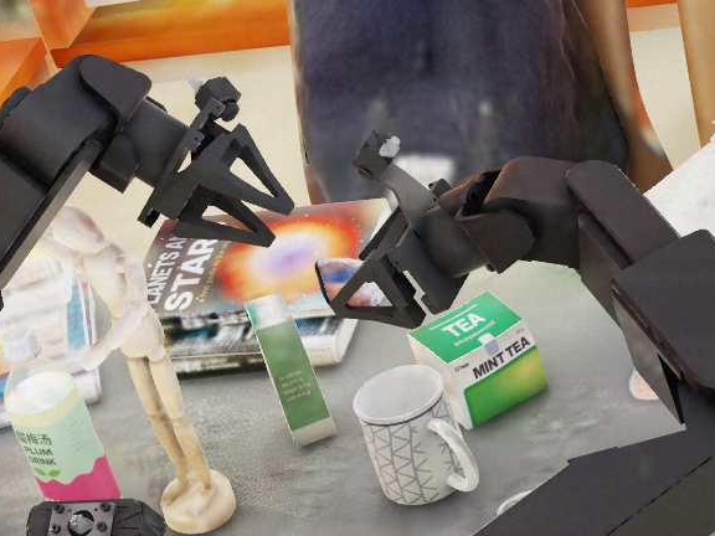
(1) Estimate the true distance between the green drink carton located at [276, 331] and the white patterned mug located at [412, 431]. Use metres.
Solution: 0.17 meters
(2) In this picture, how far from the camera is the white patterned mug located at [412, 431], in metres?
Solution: 2.69 meters
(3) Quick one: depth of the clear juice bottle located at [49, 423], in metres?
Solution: 2.75 meters
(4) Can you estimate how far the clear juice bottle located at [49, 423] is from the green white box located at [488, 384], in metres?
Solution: 0.38 meters
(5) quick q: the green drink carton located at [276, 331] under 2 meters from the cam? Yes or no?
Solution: no
